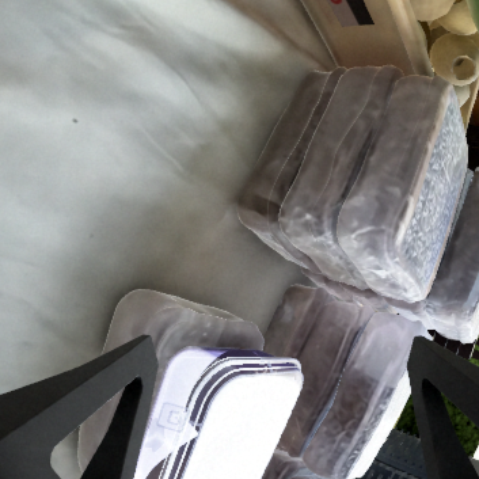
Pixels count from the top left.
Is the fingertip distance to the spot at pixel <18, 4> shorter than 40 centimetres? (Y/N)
Y
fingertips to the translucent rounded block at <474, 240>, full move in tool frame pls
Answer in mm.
The gripper should go 145 millimetres right, 20 millimetres down and 140 millimetres forward.
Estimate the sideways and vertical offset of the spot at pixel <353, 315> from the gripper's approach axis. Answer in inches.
In the gripper frame, pointing the fingers straight at the spot at pixel <353, 315> calls for a shift of 2.1 inches right and 3.3 inches down.
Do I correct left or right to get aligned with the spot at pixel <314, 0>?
Right, that's it.
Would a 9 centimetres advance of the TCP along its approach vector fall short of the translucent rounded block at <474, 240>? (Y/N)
Y
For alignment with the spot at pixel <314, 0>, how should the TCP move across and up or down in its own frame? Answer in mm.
Aligning the claw with the spot at pixel <314, 0> in gripper coordinates takes 21 millimetres right and 154 millimetres up.
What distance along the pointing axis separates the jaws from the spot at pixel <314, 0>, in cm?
About 18.7 centimetres.
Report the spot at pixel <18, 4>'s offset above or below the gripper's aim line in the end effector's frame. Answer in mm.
For the arm to point straight at the spot at pixel <18, 4>, its up/down shift in the gripper's frame is 131 millimetres up.
